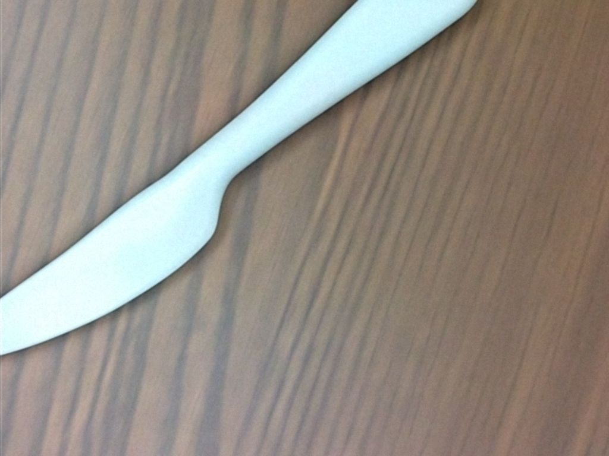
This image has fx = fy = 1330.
the table knife at <327, 67> distance from pixel <530, 259> - 7.9 cm
pixel <279, 187> / pixel <165, 245> distance - 3.6 cm
camera range to pixel <260, 156> - 35.8 cm
